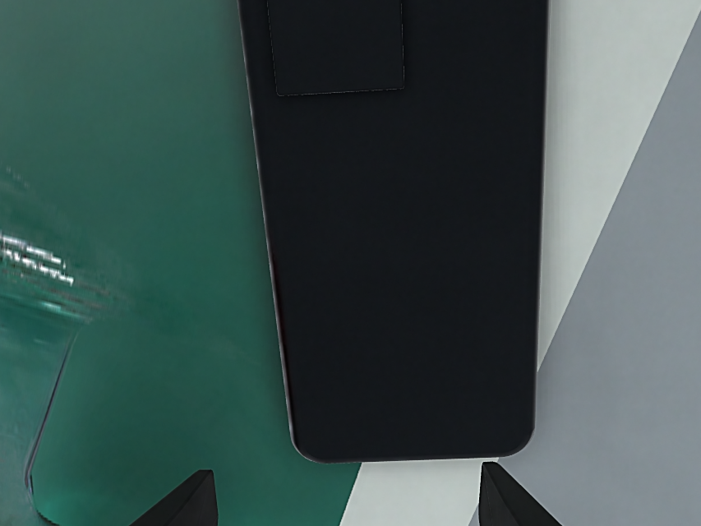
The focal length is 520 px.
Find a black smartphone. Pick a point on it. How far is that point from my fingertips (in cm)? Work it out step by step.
Where the fingertips would meet: at (346, 491), depth ≈ 10.6 cm
Black smartphone: at (412, 30), depth ≈ 13.3 cm
Ahead = object depth - fingertip depth = 13.3 - 10.6 = 2.7 cm
Right of the fingertips ≈ 1.5 cm
Down from the fingertips ≈ -10.5 cm
Distance = √(ahead² + right² + down²) = √(2.7² + 1.5² + (-10.5)²) = 10.9 cm
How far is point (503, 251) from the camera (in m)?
0.150
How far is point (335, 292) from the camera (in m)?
0.155
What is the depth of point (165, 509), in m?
0.087
